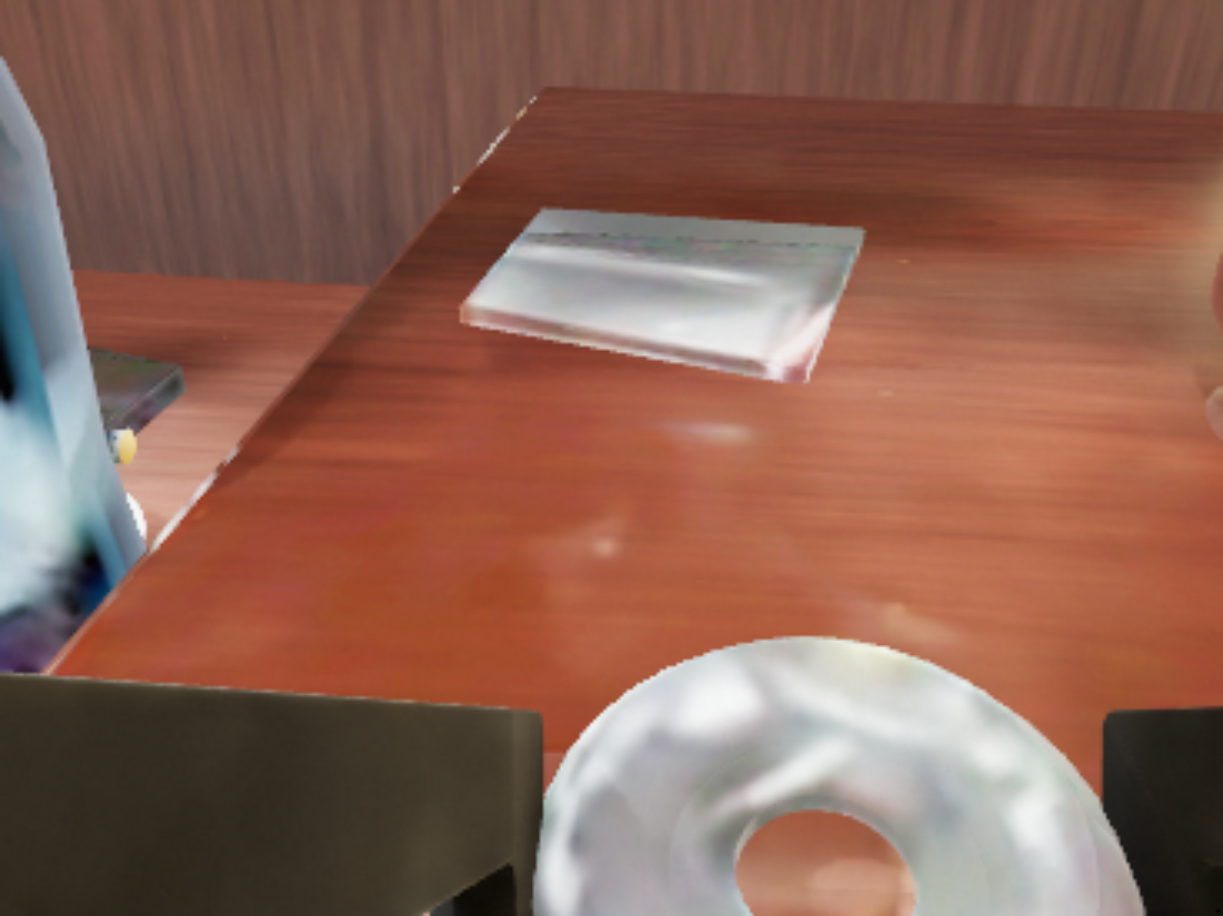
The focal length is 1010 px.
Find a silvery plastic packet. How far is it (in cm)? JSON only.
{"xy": [798, 281], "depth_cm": 24.3}
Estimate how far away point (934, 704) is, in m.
0.092
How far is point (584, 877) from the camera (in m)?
0.075
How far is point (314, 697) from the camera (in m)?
0.036
